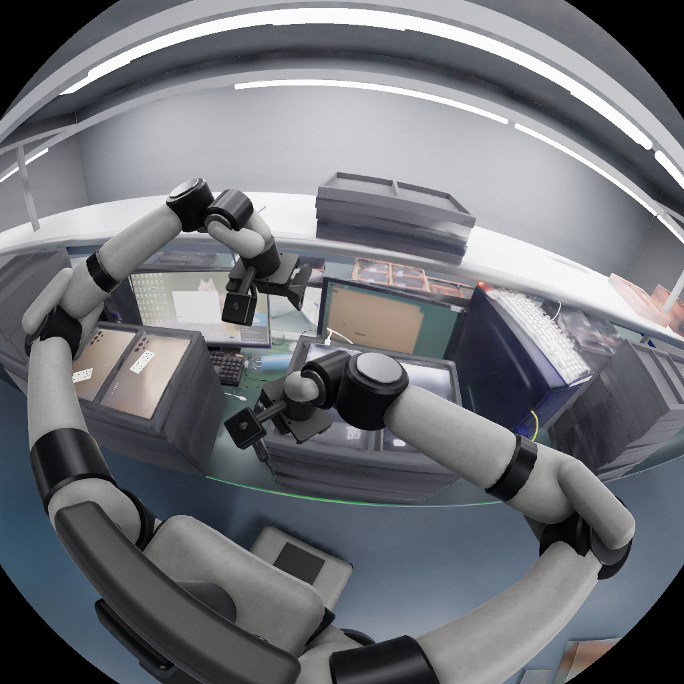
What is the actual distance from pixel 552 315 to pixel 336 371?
3.195 feet

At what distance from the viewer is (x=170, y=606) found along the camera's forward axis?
0.081m

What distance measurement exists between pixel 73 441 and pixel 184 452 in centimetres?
50.5

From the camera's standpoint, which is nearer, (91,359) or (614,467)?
(91,359)

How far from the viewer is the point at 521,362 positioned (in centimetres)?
67.1

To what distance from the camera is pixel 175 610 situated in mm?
80

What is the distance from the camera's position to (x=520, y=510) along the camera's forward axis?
19.0 cm

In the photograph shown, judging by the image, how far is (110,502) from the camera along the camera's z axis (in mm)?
153

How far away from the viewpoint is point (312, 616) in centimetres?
17.1

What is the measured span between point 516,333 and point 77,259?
1715 millimetres

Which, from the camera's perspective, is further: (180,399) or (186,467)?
(186,467)

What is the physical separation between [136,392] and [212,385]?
0.924 feet

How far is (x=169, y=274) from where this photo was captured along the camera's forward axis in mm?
808

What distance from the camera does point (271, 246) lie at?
14.56 inches

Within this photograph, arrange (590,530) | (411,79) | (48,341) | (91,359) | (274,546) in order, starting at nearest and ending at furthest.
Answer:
(590,530)
(48,341)
(91,359)
(411,79)
(274,546)

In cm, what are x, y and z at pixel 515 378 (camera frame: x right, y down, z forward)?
(49.5, 10.4, 69.4)

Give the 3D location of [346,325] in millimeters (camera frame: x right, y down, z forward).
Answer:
(15, -58, 992)

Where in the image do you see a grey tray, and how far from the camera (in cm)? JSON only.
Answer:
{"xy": [369, 185], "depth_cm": 80.5}
